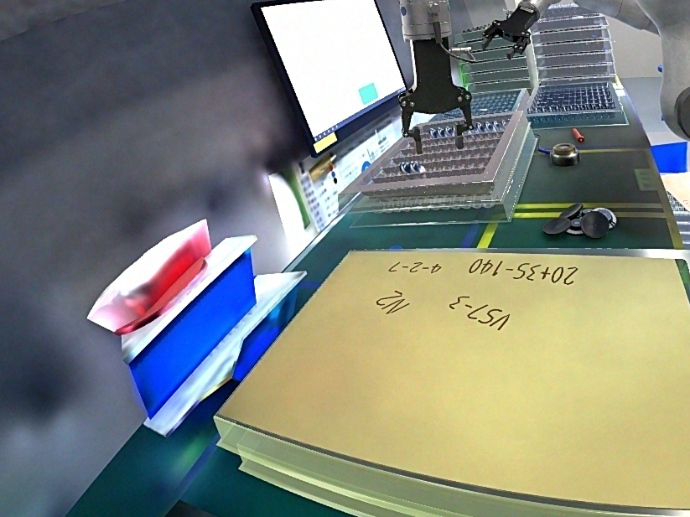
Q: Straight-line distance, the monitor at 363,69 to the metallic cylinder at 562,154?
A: 45.5 centimeters.
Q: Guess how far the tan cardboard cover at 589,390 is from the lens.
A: 22.0 centimeters.
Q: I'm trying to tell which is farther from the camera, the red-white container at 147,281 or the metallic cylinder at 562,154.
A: The metallic cylinder.
